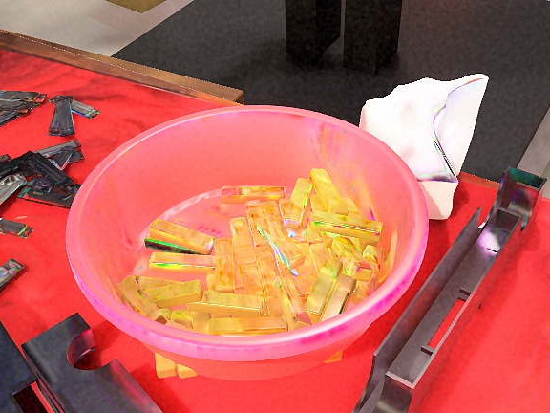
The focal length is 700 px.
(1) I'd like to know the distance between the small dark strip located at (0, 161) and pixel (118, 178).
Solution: 116 mm
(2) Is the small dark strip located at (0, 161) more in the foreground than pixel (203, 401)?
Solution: no
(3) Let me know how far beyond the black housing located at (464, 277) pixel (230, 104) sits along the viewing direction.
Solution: 134 mm
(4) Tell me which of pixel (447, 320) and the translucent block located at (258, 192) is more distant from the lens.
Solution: the translucent block located at (258, 192)
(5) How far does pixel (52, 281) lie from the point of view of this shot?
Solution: 368 mm
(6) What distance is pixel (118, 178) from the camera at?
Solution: 370 mm
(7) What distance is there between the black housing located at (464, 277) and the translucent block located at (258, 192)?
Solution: 123 mm
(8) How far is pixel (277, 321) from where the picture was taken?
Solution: 322 mm
